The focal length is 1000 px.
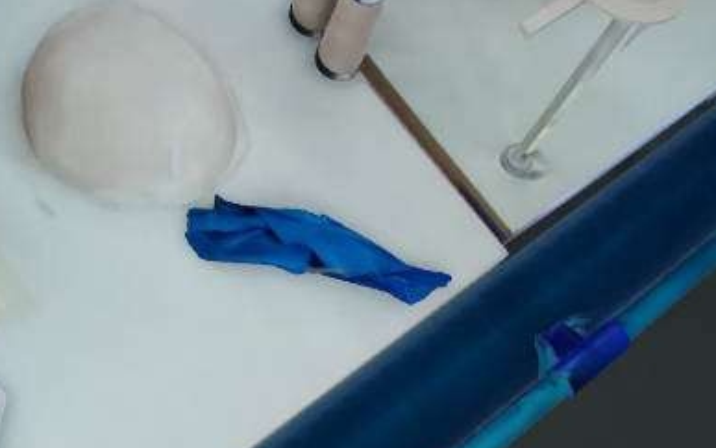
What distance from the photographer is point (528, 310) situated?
43.19 inches

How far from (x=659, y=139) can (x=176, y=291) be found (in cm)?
135.8

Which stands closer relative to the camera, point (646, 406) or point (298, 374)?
point (298, 374)

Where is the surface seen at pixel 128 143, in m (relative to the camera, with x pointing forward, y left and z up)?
(0.787, 0.180, 0.063)

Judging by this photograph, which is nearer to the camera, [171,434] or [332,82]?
[171,434]

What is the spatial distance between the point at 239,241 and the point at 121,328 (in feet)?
0.378

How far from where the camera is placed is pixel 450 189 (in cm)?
88.3

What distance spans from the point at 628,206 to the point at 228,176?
1.716ft

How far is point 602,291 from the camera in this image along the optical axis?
1090 mm

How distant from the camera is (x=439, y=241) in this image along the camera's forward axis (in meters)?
0.861

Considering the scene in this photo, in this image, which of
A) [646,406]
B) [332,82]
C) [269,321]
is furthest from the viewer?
[646,406]

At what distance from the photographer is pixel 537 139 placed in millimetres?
856

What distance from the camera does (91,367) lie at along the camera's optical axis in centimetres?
75.1

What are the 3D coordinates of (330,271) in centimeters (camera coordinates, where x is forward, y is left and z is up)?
(80.7, 2.2, -3.8)

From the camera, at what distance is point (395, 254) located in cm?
84.6

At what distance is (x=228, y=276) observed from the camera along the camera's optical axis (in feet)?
2.637

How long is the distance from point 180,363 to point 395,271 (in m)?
0.190
